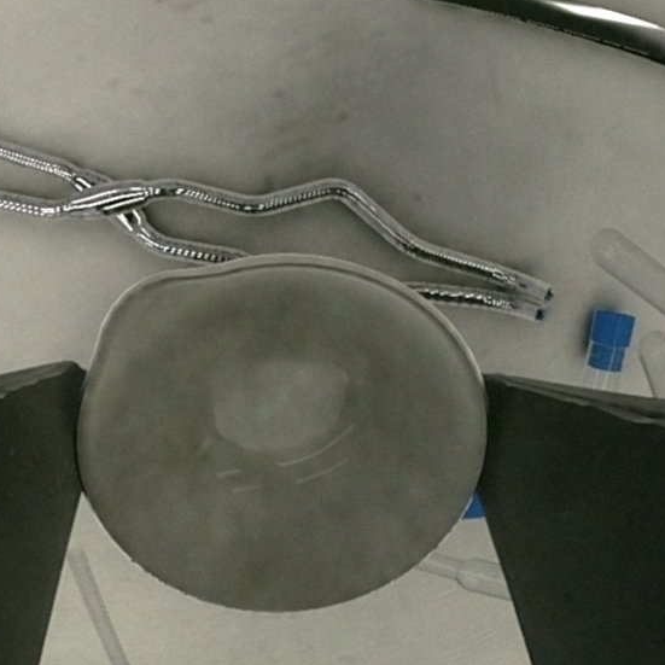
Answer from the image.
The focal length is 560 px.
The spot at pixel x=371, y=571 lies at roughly 97 millimetres from the camera.
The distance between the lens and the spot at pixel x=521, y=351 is 161 millimetres.
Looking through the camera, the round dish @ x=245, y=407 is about 108 millimetres away.
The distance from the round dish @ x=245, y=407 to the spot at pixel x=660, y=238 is 134 millimetres.
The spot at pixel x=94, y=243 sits 136 millimetres from the camera.
